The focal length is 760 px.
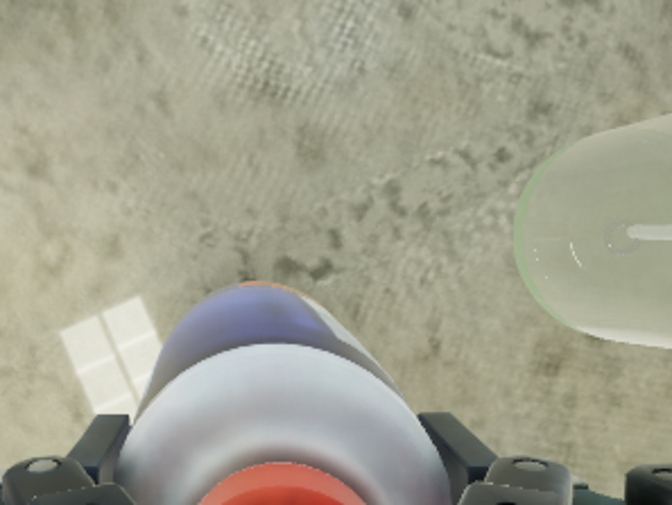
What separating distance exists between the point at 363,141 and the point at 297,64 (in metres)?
0.04

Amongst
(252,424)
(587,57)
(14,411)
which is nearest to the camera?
(252,424)

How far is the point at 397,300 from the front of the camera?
0.29 meters

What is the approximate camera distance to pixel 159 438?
0.13 meters

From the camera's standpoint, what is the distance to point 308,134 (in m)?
0.29

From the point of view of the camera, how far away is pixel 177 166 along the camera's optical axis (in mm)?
284

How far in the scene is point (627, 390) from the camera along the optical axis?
0.30 m

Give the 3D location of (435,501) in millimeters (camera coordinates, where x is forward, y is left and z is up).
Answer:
(133, -16, -42)

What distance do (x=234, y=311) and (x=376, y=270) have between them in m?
0.12

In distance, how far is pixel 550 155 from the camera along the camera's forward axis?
30.1 cm

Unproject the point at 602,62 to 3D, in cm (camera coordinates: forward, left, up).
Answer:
(30.2, -10.1, 7.3)

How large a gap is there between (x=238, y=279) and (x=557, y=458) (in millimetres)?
138

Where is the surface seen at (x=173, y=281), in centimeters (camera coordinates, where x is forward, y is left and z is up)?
(28.5, 6.2, -1.1)

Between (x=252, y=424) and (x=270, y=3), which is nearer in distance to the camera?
(x=252, y=424)

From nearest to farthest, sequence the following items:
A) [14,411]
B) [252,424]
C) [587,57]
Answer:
[252,424], [14,411], [587,57]

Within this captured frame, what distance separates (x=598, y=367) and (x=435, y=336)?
0.205 ft

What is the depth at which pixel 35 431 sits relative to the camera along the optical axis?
28.0 cm

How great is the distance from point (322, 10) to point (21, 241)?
0.15 m

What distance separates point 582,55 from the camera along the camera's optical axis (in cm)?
30.1

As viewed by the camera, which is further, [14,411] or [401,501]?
[14,411]

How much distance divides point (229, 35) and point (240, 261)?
87 mm

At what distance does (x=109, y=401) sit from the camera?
0.28 meters
